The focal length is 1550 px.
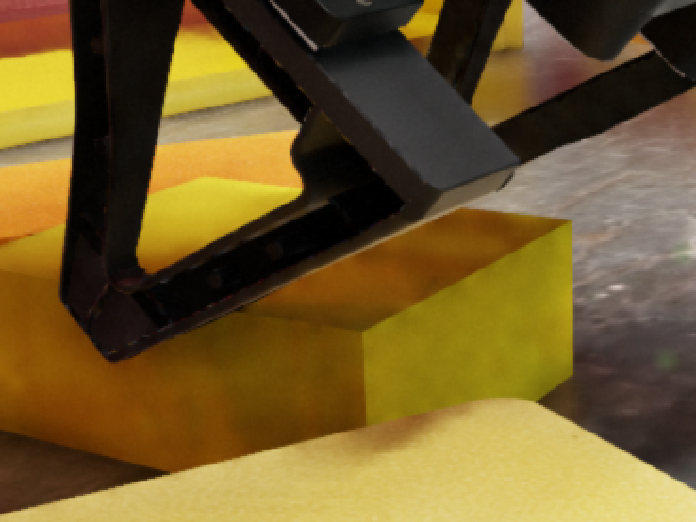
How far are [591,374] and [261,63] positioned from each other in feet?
0.39

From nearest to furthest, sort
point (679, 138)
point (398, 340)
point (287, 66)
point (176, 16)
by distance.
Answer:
1. point (287, 66)
2. point (176, 16)
3. point (398, 340)
4. point (679, 138)

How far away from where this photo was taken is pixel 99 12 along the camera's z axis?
8.09 inches

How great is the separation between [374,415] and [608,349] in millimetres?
86

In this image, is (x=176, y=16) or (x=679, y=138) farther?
(x=679, y=138)

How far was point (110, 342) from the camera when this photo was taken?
22.9 cm

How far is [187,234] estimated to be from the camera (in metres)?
0.28

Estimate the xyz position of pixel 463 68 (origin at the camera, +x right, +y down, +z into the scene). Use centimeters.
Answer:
(2.2, -3.7, 29.6)

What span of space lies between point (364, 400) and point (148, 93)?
5.5 centimetres

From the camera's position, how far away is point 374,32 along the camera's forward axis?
0.18 m

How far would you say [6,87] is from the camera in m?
0.54

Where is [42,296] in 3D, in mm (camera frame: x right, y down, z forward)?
(-51, 6, 258)

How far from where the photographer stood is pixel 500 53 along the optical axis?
650 mm

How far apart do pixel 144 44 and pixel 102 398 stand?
7.4 cm

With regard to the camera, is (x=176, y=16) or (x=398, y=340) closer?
(x=176, y=16)

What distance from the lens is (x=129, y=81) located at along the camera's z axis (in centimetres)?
20.6

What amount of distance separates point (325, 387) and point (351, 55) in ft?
0.22

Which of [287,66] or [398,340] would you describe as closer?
[287,66]

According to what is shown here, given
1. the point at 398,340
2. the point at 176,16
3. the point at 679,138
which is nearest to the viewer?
the point at 176,16

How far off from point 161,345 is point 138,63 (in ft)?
0.18

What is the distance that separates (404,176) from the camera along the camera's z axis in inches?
6.66

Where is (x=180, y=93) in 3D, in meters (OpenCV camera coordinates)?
(-0.059, -0.059, 0.545)

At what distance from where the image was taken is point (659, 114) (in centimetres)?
51.6
